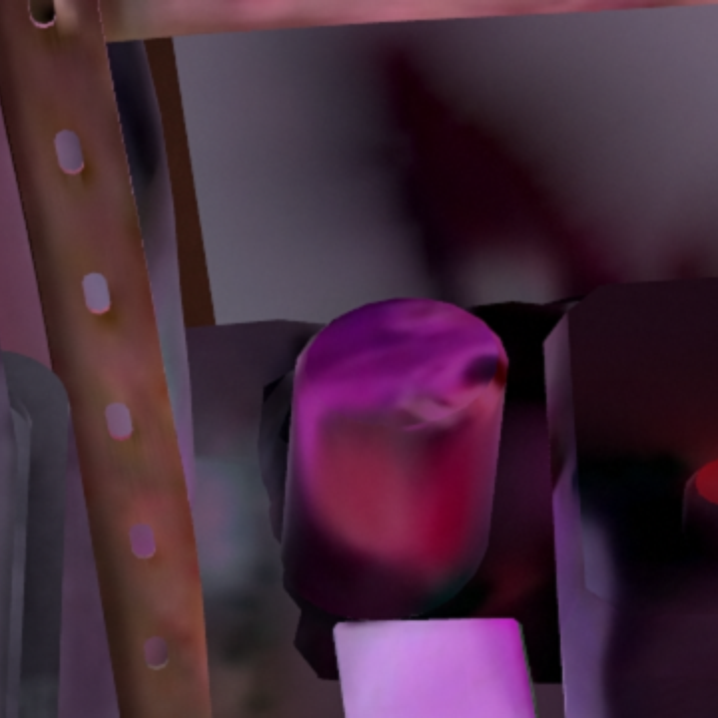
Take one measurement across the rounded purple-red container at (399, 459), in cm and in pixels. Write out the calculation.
Physical size ≈ 7.7 cm
Edge pixels: (289, 448), (496, 470)
Size in pixels = √((496 - 289)² + (470 - 448)²) = 208 px
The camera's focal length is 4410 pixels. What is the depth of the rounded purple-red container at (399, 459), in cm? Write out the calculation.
Distance from the camera = focal length · physical size / size in pixels = 4410 · 7.7 / 208 = 163.3 cm
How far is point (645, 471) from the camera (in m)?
1.55
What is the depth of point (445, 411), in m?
1.60
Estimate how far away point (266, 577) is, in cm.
167.6
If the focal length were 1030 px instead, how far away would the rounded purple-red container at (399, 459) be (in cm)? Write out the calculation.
Distance from the camera = focal length · physical size / size in pixels = 1030 · 7.7 / 208 = 38.1 cm
